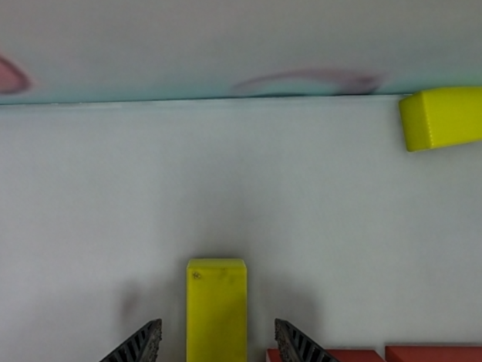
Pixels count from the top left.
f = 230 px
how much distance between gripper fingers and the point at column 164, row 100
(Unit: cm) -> 11.3
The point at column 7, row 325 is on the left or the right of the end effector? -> left
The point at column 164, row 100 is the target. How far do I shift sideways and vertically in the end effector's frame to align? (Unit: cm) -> 3.0 left, 8.4 up
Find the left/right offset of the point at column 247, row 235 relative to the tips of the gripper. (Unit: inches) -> 0.7 right
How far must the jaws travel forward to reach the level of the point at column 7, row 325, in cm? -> 1.2
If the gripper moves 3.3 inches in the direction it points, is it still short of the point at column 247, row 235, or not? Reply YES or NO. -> NO
